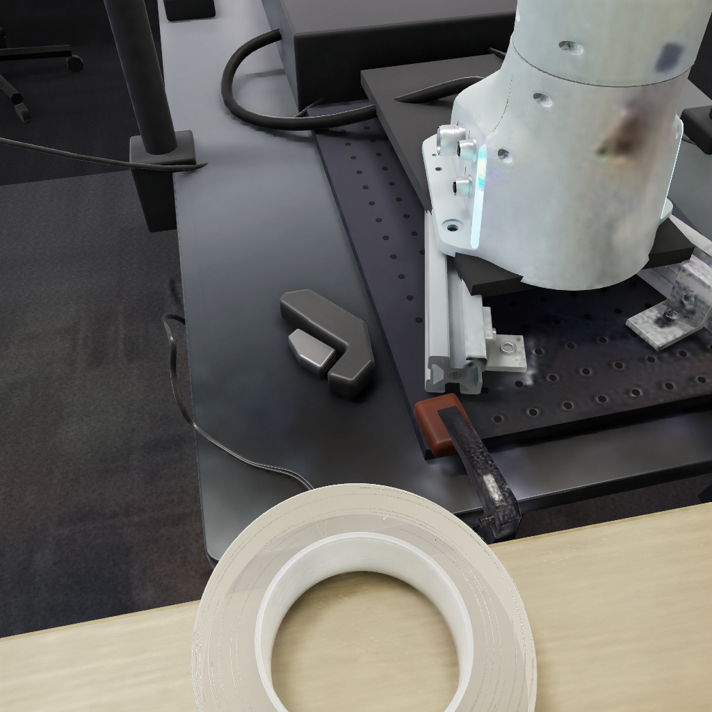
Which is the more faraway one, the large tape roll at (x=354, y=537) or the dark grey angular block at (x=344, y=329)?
The dark grey angular block

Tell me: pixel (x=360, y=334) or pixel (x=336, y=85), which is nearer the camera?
Pixel (x=360, y=334)

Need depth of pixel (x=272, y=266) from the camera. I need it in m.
Approx. 0.586 metres

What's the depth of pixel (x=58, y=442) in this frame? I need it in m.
Approx. 1.369 metres

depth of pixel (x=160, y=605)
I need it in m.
Approx. 1.137 metres

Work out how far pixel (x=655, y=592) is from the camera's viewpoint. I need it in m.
Approx. 0.291 metres

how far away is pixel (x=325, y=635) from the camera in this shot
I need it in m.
Approx. 0.281 metres

